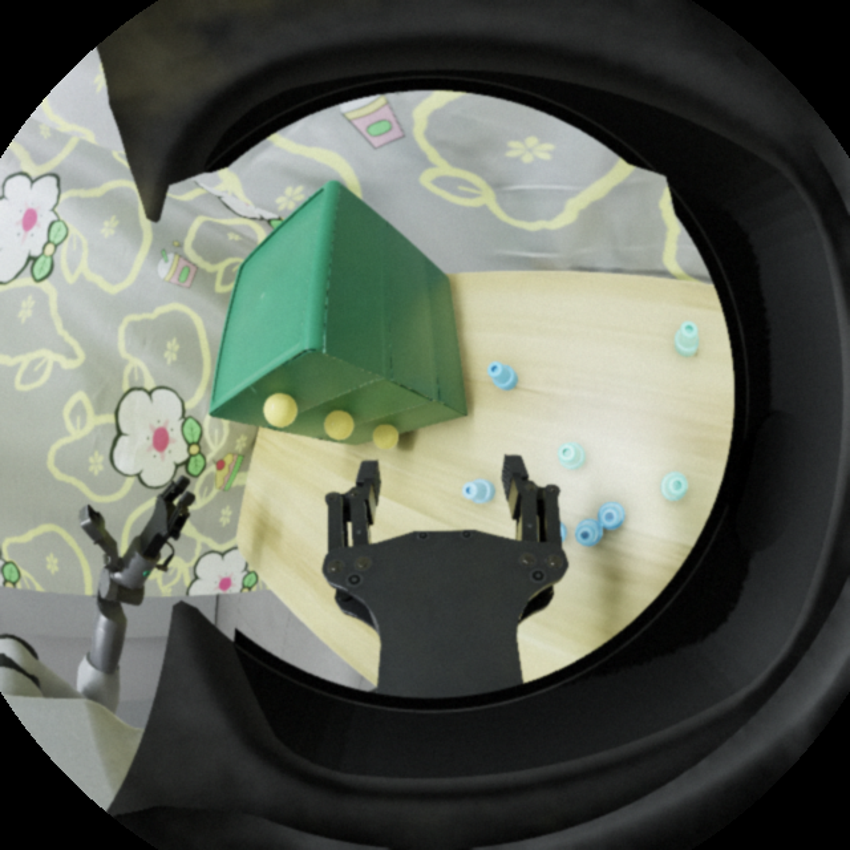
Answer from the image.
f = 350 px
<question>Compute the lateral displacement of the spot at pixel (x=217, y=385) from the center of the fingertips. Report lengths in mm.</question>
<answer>Left: 232 millimeters.</answer>
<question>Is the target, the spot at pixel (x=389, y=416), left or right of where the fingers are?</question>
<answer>Left.</answer>
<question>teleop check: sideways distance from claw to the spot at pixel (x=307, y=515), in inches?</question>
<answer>Left: 8.2 inches.</answer>
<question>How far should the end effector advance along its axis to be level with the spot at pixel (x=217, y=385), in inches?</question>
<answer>6.0 inches.</answer>
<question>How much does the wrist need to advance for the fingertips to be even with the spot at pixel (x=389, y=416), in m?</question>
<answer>0.191 meters.</answer>
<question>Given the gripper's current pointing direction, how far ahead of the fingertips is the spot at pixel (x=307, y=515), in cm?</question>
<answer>23.2 centimeters.</answer>
